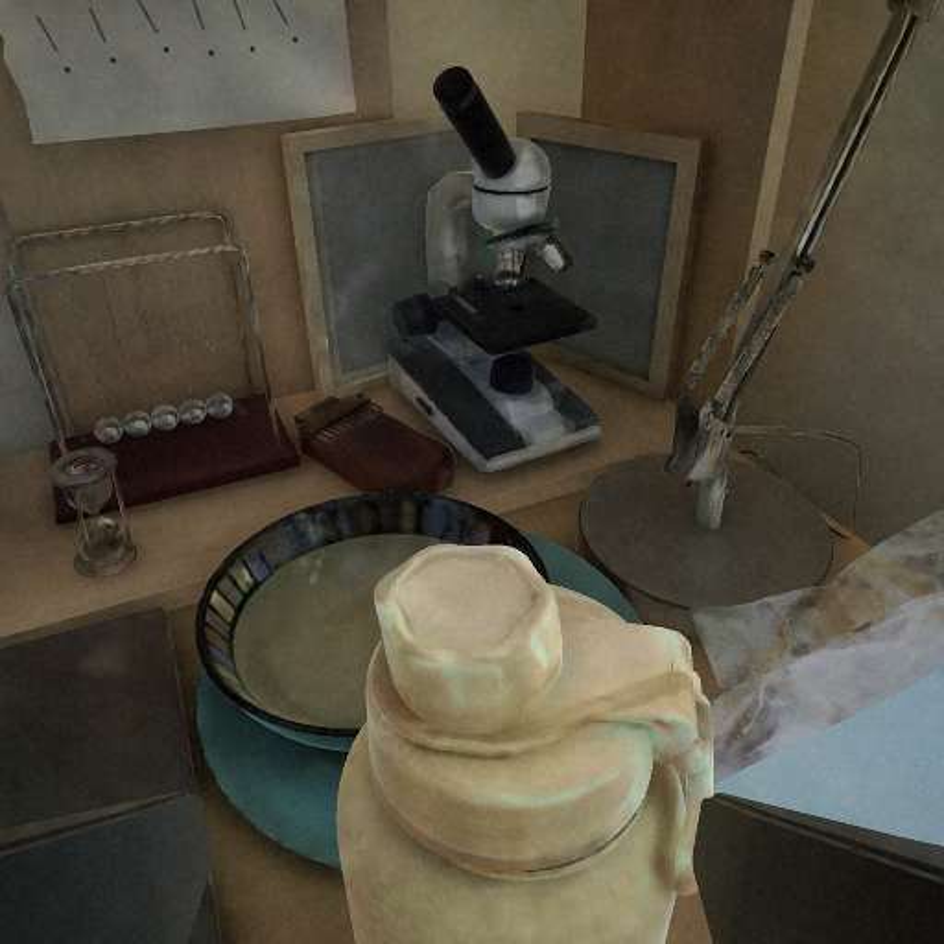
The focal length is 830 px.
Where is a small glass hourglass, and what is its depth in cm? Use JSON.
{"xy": [93, 482], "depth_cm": 52.3}
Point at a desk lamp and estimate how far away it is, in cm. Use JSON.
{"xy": [771, 541], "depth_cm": 56.6}
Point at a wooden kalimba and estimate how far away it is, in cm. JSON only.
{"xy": [343, 426], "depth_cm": 68.2}
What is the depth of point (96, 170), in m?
0.616
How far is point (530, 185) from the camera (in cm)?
56.8
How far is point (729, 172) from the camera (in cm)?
62.2
